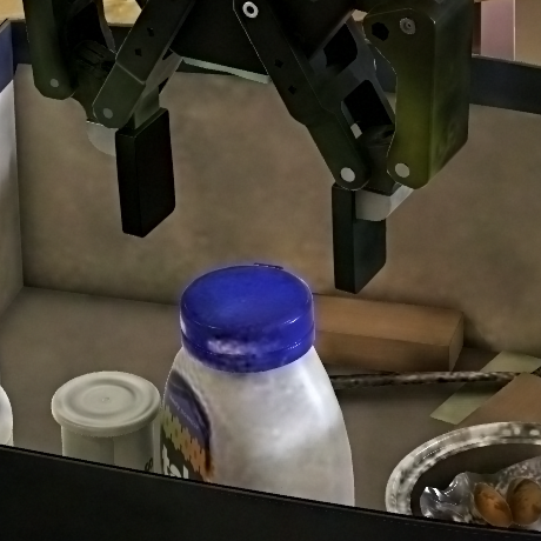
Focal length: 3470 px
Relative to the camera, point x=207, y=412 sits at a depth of 106.7 centimetres.
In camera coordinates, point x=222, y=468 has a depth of 106.6 centimetres.
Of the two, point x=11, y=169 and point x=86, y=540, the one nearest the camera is point x=86, y=540.
